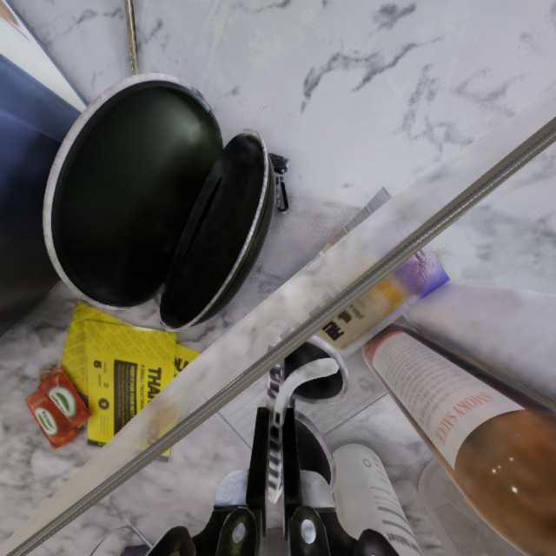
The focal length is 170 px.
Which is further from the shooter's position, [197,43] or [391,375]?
[197,43]

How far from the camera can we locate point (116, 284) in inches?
5.58

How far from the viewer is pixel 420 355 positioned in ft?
0.335

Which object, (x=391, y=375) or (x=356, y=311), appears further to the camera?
(x=356, y=311)

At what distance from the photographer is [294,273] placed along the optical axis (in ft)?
0.523

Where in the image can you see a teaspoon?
[131, 22]

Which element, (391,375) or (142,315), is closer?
(391,375)

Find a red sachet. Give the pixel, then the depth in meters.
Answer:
(37,407), 0.189 meters

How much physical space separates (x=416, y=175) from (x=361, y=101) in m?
0.076

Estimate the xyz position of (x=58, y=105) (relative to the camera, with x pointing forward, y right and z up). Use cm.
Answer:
(11.1, -14.4, 11.3)

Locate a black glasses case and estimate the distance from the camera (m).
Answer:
(195, 201), 0.142 m

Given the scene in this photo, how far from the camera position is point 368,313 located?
0.134m

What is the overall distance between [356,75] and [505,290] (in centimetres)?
18.8

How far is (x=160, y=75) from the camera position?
0.091m

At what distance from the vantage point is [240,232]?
0.151 m

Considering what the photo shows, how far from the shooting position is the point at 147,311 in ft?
0.573

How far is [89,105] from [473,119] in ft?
0.838

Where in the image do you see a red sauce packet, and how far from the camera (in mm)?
[51,386], 183 mm

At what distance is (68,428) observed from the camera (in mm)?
191

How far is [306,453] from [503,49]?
326mm

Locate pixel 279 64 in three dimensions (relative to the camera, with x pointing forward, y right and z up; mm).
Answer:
(142, 1, 179)

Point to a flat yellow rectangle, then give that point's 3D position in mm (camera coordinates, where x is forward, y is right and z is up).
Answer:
(78,369), at (186, -219, -101)
